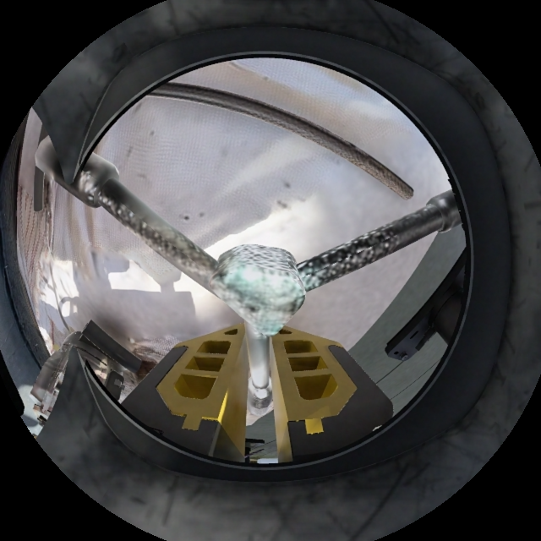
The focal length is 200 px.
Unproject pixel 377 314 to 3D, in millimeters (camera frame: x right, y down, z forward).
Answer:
(112, 46, 186)

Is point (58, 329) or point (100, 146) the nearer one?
point (100, 146)

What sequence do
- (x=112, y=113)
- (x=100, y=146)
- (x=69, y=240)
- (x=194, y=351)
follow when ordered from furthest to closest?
(x=69, y=240)
(x=100, y=146)
(x=194, y=351)
(x=112, y=113)

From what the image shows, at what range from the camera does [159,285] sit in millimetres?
142

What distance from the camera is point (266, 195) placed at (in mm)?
120

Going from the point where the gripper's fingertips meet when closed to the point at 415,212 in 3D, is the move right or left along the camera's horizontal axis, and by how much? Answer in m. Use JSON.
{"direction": "right", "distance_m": 0.055}

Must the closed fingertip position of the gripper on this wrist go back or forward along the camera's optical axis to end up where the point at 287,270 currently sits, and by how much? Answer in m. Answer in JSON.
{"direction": "back", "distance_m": 0.041}

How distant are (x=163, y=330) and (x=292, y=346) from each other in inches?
5.74

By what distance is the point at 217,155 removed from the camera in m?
0.11

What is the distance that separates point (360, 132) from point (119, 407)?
152mm

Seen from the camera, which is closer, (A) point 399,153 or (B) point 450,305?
(A) point 399,153

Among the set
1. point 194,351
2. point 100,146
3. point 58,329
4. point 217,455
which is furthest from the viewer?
point 58,329

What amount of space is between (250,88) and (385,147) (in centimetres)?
9.9

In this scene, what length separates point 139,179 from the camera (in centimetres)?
10.2

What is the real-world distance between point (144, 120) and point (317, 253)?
0.16m

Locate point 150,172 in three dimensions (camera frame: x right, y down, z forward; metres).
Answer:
(-0.077, -0.063, 0.102)

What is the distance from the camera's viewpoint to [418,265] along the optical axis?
6.32 inches

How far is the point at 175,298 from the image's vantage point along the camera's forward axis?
15.2 cm

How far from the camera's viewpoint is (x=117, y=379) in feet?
0.49

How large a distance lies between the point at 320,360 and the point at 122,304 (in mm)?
184

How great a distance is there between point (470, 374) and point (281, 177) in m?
0.12

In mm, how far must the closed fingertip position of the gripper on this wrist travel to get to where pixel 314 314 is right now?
91

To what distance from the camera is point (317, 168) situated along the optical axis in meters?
0.11

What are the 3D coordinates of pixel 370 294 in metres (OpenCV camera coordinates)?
(0.094, 0.023, 0.171)

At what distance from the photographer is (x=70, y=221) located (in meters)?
0.10

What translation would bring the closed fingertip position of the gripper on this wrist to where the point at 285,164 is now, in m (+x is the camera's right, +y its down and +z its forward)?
(0.015, -0.095, 0.013)
